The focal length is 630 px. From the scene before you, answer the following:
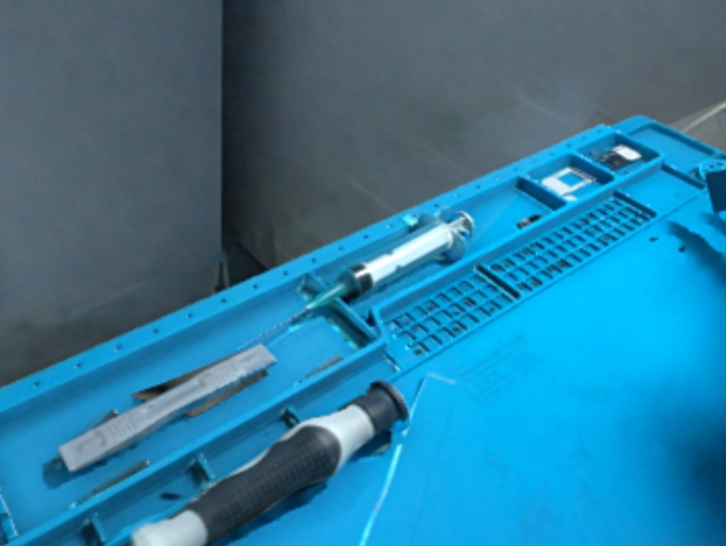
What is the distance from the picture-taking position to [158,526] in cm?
16.4

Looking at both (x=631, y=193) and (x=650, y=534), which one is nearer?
(x=650, y=534)

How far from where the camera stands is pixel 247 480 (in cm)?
18.0

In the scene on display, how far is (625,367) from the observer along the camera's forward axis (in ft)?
0.864

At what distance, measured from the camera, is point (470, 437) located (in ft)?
0.741

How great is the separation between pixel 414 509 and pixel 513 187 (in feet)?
0.643

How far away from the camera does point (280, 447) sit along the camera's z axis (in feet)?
0.621

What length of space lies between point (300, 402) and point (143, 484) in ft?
0.201

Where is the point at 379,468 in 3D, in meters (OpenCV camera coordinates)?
(0.002, 0.064, 0.210)

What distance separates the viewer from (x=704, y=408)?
25.5 cm

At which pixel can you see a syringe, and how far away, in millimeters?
(447, 245), 288 millimeters

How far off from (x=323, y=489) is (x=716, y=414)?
0.148 m

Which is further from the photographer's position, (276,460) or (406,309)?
(406,309)

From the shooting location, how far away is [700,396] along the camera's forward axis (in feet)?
0.849

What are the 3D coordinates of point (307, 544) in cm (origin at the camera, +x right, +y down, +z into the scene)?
(-1.9, 8.0, 18.7)

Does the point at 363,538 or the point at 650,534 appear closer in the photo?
the point at 363,538

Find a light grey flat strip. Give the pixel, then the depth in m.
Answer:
[222, 379], 0.214 m

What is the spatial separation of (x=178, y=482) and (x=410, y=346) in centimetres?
10.2

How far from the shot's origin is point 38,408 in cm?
20.0
